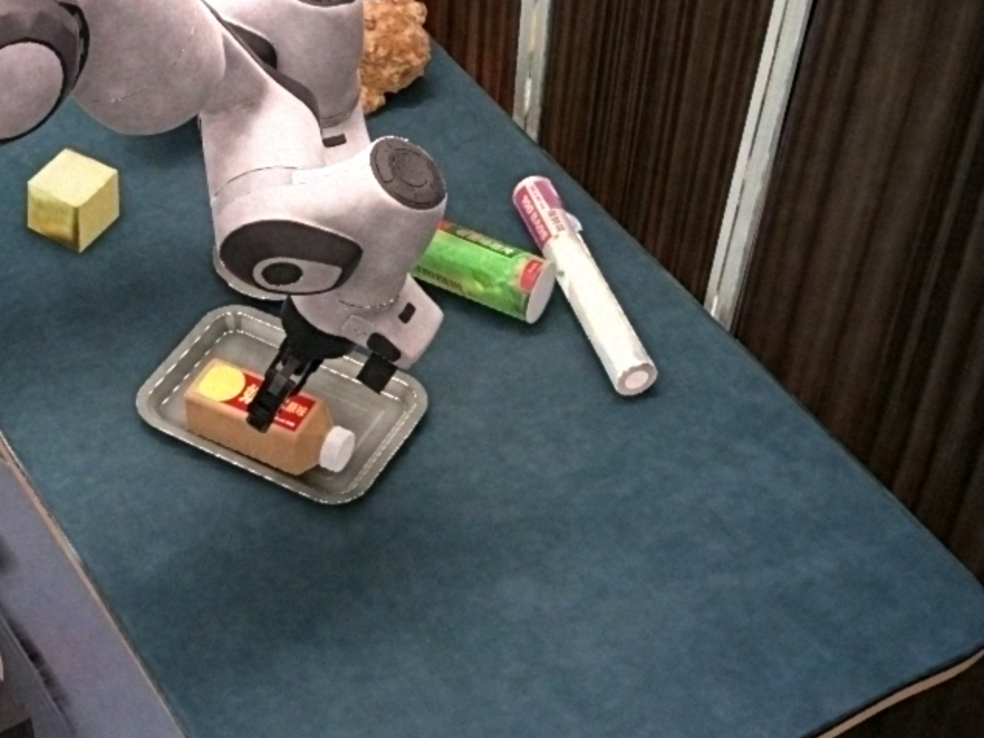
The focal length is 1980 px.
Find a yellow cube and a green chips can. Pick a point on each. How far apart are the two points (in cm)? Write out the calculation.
Yellow cube: at (70, 212), depth: about 201.1 cm
Green chips can: at (483, 262), depth: about 195.8 cm
Gap across the image: about 42.1 cm
Depth gap = 201.1 - 195.8 = 5.3 cm
Straight-line distance = sqrt(gap across the image^2 + depth gap^2) = sqrt(42.1^2 + 5.3^2) = 42.4 cm
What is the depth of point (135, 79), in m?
1.318
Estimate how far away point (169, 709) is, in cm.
165.9
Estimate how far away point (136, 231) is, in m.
2.066
